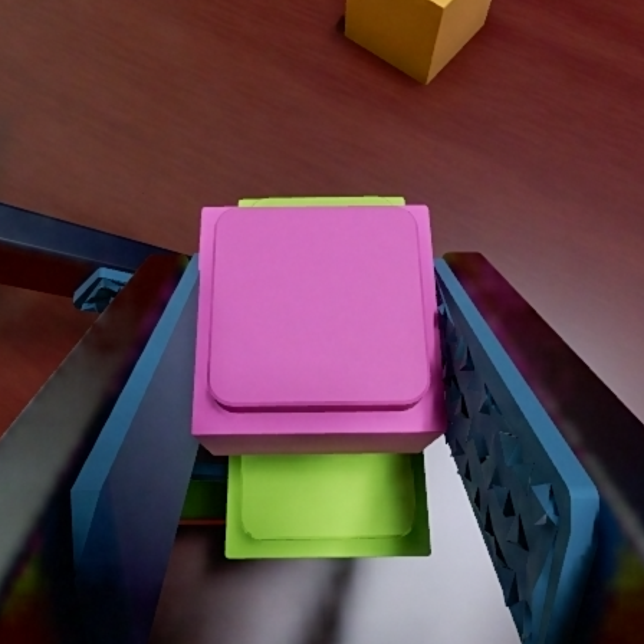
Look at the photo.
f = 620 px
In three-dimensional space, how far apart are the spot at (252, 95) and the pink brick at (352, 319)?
13.1 cm
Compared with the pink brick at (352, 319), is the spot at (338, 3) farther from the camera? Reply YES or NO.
YES
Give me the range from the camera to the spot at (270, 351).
7.4 cm
